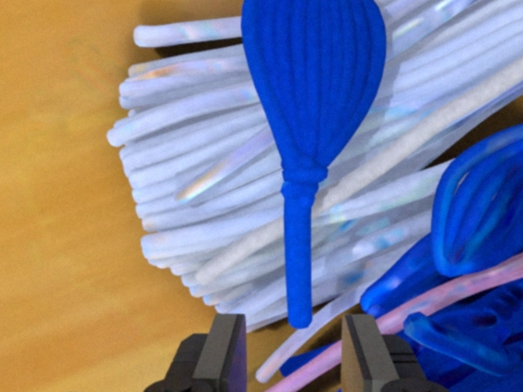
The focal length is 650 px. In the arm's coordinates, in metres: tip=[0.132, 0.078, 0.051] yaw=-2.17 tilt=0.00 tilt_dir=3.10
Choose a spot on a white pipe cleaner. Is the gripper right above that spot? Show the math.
White pipe cleaner: pixel (453, 106)
Spot straight below the gripper: (292, 296)
Gap right in the picture ~ 0.047 m
Gap up in the picture ~ 0.055 m
Picture right, in the arm's axes = (cos(yaw), sin(yaw)) = (cos(-2.17), sin(-2.17)) = (-0.564, -0.826)
Picture up, in the arm's axes = (-sin(yaw), cos(yaw)) = (0.826, -0.564)
Move = gap right * picture right + gap up * picture up = 0.047 * (-0.564, -0.826) + 0.055 * (0.826, -0.564) = (0.019, -0.070) m
Target = tip + move = (0.132, 0.078) + (0.019, -0.070) = (0.151, 0.008) m
Distance to move = sqrt(0.019**2 + (-0.070)**2) = 0.073 m
Lined up (within 0.02 m)? 0.073 >= 0.02, so no
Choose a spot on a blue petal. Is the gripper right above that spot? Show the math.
Blue petal: pixel (329, 37)
Spot straight below the gripper: (292, 296)
Gap right in the picture ~ 0.010 m
Gap up in the picture ~ 0.074 m
Picture right, in the arm's axes = (cos(yaw), sin(yaw)) = (cos(-2.17), sin(-2.17)) = (-0.564, -0.826)
Picture up, in the arm's axes = (-sin(yaw), cos(yaw)) = (0.826, -0.564)
Move = gap right * picture right + gap up * picture up = 0.010 * (-0.564, -0.826) + 0.074 * (0.826, -0.564) = (0.055, -0.050) m
Target = tip + move = (0.132, 0.078) + (0.055, -0.050) = (0.187, 0.028) m
Distance to move = sqrt(0.055**2 + (-0.050)**2) = 0.074 m
Lined up (within 0.02 m)? 0.074 >= 0.02, so no
